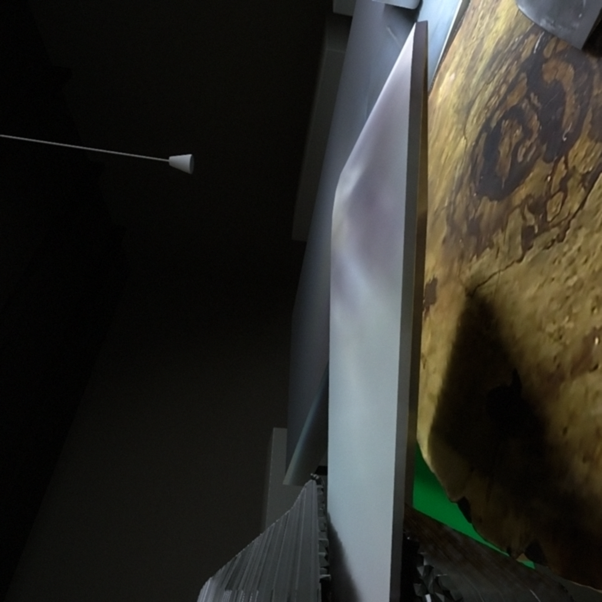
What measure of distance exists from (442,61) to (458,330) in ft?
1.47

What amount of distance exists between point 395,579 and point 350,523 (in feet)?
0.06

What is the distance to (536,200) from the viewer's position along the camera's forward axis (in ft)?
0.97

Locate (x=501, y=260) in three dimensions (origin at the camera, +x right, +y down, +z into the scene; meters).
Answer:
(0.183, -0.037, 0.332)

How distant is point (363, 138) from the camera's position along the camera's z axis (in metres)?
0.08

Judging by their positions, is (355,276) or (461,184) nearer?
(355,276)

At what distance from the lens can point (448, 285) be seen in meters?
0.43

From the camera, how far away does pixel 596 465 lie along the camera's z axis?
0.700ft

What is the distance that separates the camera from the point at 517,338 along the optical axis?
29.5 cm

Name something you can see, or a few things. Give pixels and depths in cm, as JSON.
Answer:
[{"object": "metal tray", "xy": [370, 499], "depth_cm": 7.9}]

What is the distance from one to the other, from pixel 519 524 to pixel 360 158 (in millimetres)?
305

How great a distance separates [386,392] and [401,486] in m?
0.02

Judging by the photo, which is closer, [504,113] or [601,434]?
[601,434]

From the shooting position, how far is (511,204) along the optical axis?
32.8 cm

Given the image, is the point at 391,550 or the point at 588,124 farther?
the point at 588,124

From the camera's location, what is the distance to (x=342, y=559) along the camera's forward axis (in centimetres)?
9.4

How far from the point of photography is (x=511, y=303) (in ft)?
1.01

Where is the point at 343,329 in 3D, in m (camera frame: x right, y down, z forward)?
(0.010, 0.007, 0.087)
